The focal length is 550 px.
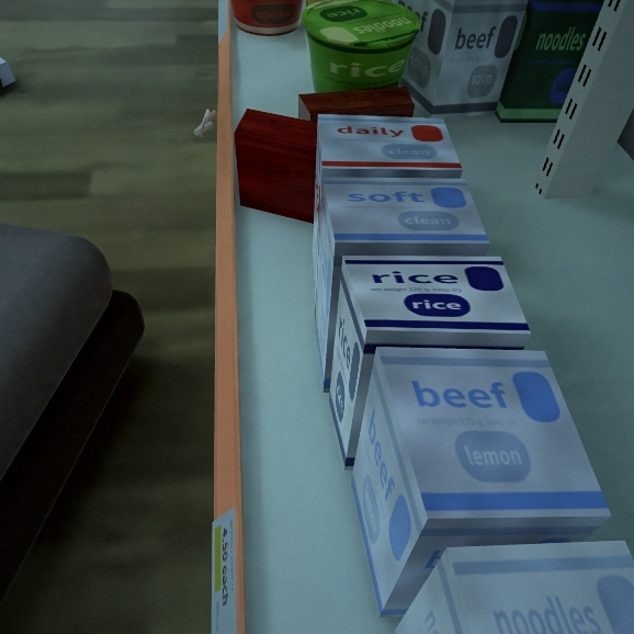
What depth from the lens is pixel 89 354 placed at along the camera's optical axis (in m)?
0.50

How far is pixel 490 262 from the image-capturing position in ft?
1.00

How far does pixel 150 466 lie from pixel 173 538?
77 mm

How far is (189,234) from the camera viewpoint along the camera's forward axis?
0.77 m

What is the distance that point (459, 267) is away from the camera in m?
0.30

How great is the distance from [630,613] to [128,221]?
0.75 m

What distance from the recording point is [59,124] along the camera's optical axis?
37.49 inches

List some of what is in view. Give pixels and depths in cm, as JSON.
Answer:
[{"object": "green noodle tub", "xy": [380, 41], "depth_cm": 61.6}]

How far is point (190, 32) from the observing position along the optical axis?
48.21 inches

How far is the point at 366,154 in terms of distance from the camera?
37.3cm

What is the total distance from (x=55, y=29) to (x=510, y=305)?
51.62 inches

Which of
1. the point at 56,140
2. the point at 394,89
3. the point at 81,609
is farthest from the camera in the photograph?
the point at 56,140

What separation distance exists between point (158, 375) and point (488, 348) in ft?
1.41

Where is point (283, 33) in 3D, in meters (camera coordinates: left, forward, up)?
(0.053, 0.870, 0.452)

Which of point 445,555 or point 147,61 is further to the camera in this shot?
point 147,61

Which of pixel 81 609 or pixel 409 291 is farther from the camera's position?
pixel 81 609

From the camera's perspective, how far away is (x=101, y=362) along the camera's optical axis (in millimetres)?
506

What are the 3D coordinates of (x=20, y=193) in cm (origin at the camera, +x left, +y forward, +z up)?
(44.6, 82.1, 18.5)
